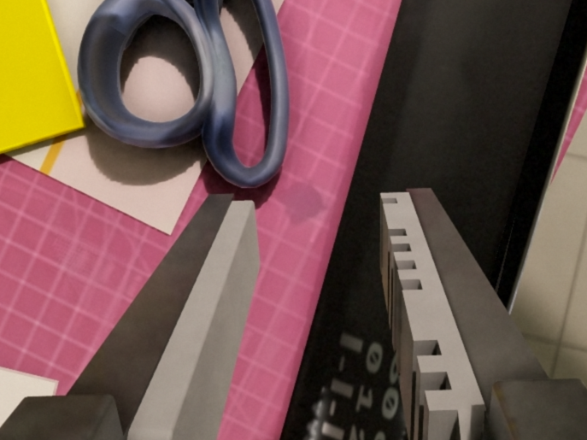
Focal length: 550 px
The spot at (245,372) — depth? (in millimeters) 182 mm
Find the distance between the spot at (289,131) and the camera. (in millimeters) 178 mm
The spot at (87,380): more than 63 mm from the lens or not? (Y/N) N
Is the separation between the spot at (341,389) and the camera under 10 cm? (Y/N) N
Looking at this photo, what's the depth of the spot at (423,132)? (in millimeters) 171 mm
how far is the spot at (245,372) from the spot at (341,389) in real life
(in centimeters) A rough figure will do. 3 cm
